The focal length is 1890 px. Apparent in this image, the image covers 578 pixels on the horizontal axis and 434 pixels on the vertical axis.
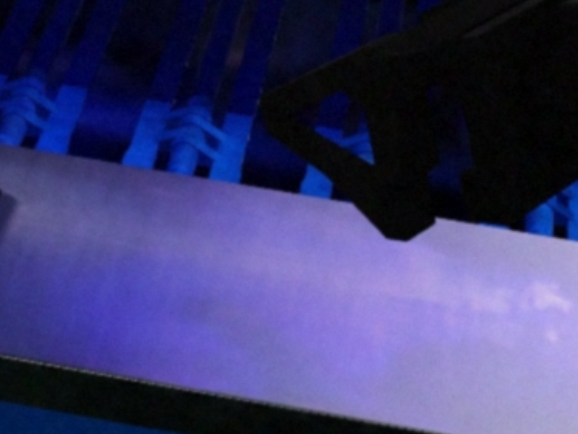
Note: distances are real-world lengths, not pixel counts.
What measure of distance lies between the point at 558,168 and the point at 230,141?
92.5cm

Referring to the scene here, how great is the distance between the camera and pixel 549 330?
52.49 inches

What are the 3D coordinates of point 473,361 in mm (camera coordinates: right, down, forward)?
(125, 99, 1297)

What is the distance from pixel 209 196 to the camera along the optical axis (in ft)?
4.64

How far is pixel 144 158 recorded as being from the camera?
1.52 m

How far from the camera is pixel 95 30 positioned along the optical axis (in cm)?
166.4

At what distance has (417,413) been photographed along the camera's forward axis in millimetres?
1249

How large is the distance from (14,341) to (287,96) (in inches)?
25.15

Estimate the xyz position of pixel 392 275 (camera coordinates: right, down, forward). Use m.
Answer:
(0.074, 0.042, 1.363)

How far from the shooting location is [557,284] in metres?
1.38

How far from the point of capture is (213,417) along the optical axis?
1.25 metres

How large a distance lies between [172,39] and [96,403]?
0.50 meters

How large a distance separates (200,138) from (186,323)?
0.898 feet

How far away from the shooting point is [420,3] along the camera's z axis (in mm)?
1763

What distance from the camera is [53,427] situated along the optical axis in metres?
1.45

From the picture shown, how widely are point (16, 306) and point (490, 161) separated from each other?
72.6 centimetres

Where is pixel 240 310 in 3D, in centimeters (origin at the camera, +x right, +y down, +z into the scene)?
(-3.3, 6.5, 131.1)

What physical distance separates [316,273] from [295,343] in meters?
0.08
